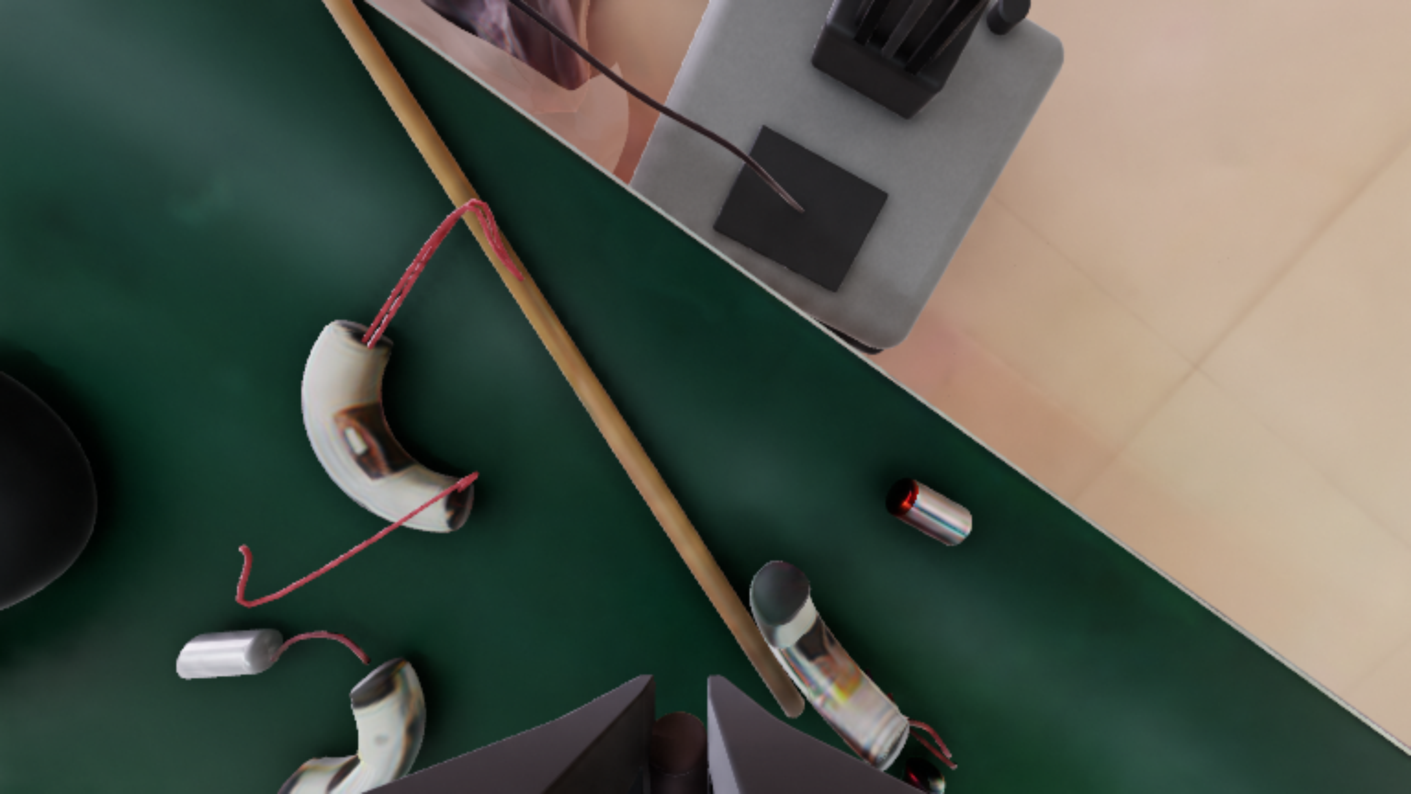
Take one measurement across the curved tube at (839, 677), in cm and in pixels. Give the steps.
True size ≈ 5.5 cm
Edge pixels: (755, 575), (900, 750)
Size in the image = sqrt((900 - 755)^2 + (750 - 575)^2) = 227 px
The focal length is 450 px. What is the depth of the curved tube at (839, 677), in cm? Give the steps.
Depth = focal length * true size / size in the image = 450 * 5.5 / 227 = 10.9 cm
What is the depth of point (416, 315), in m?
0.114
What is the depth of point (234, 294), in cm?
11.3
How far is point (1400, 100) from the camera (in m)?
0.776
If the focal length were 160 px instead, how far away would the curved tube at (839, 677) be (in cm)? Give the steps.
Depth = focal length * true size / size in the image = 160 * 5.5 / 227 = 3.9 cm
